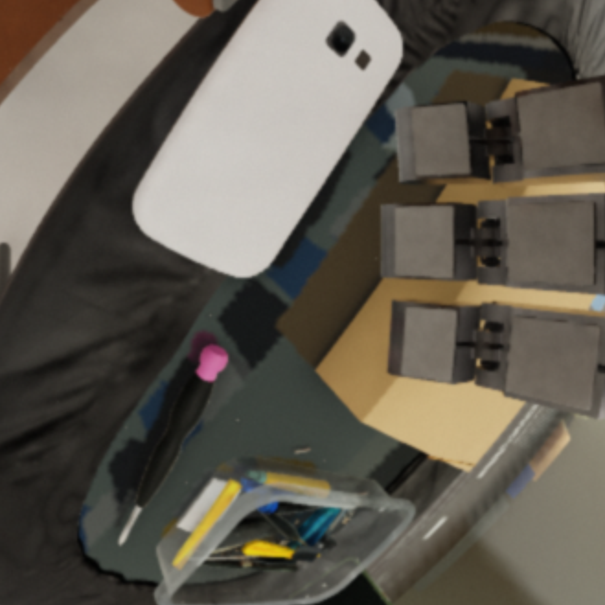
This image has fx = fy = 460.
Straight-line distance, the small screwdriver located at (195, 396) to the white back cover located at (274, 102): 126 mm.
The camera is separated from the clear plastic tool tray located at (195, 523) by 232 mm.
Along the camera's viewing axis, the small screwdriver located at (195, 396) is 196 mm out.
The range from the camera to the surface at (515, 166) is 152 mm.
The surface at (214, 265) lies at a distance from the clear plastic tool tray located at (195, 523) of about 151 mm.
In camera coordinates, the white back cover located at (274, 102) has a depth of 150 mm.
